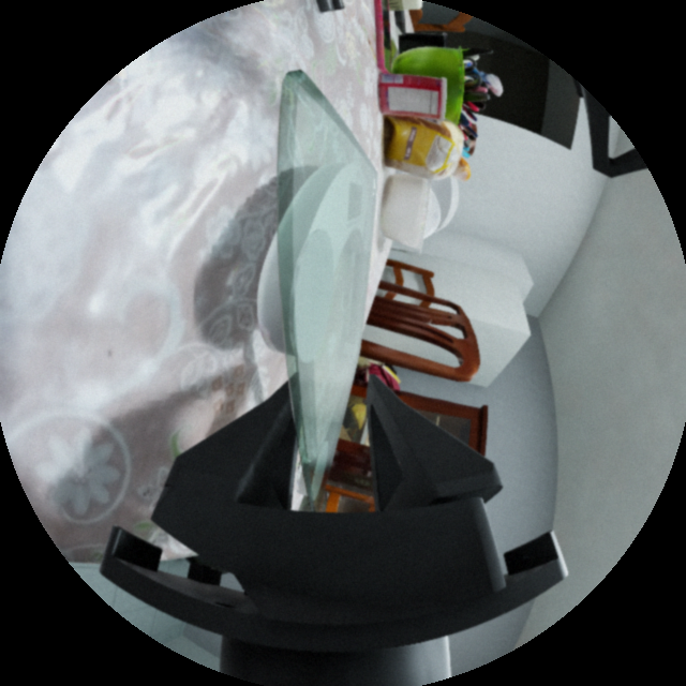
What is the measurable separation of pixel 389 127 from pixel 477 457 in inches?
17.45

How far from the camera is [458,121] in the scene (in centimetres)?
26.6

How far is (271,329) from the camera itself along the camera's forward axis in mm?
79

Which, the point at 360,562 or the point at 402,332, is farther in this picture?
the point at 402,332

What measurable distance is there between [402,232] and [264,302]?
416 millimetres

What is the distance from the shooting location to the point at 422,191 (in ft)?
1.164

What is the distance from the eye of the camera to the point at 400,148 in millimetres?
302

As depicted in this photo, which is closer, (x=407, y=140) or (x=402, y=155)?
(x=407, y=140)

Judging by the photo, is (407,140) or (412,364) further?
(412,364)

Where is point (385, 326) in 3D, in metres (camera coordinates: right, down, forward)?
(0.117, -0.046, 0.660)

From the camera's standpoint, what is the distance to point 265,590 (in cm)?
2.4

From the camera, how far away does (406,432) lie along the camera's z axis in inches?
2.44

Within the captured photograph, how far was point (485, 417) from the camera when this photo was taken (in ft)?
4.191

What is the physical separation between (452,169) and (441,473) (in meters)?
0.466

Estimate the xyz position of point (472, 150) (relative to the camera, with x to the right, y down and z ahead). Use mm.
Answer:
(338, -504, 428)

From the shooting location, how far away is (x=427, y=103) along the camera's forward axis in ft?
0.676

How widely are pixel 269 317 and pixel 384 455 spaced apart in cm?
7.1
